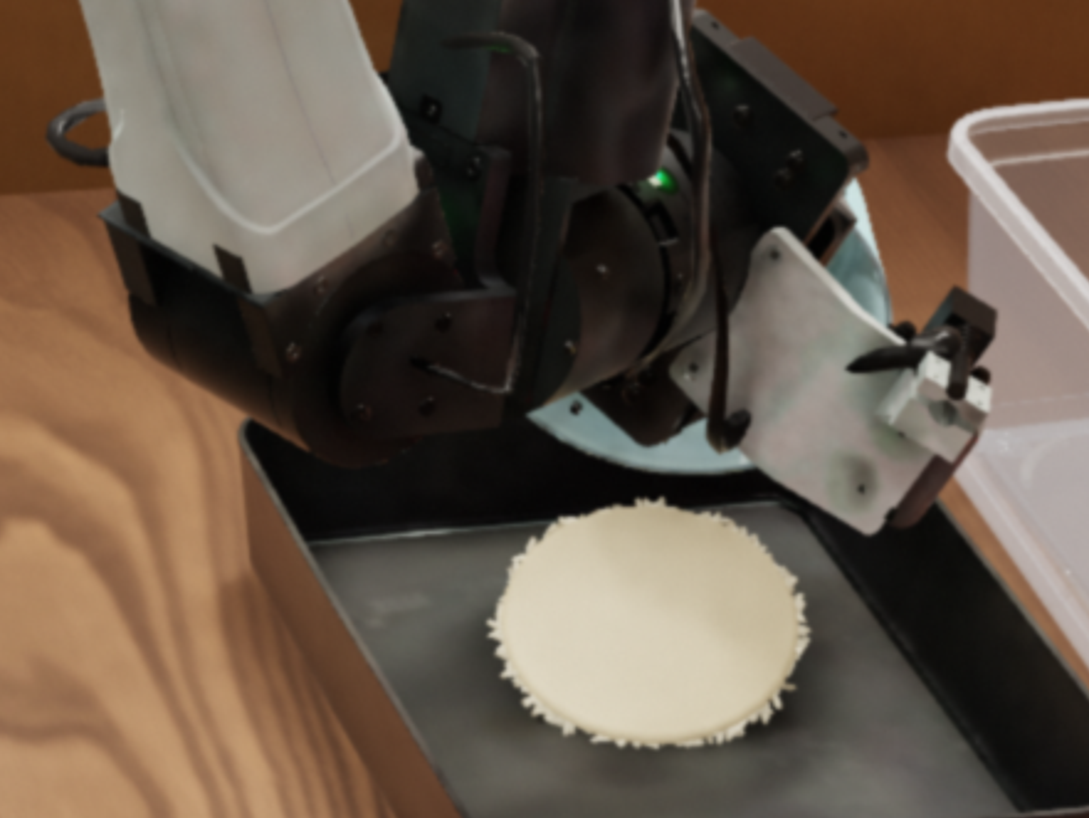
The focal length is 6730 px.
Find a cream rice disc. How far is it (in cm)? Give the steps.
Position in the image: (574, 611)
Edge pixels: (495, 640), (802, 609)
Apparent size = sqrt((802 - 495)**2 + (640 - 609)**2) = 309 px
True size ~ 8.8 cm
Depth = focal length * true size / apparent size = 6730 * 8.8 / 309 = 191.7 cm
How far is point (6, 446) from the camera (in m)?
2.029
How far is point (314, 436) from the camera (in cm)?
163.4
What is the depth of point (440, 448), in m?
1.973
